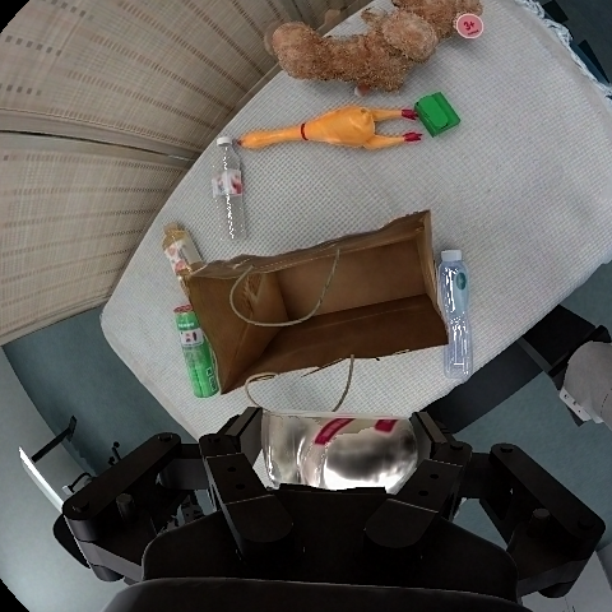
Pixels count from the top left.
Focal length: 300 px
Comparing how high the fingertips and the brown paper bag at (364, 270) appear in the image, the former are lower.
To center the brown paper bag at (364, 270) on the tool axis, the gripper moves 4 cm right and 11 cm up.
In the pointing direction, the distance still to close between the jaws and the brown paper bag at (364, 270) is 41 cm.
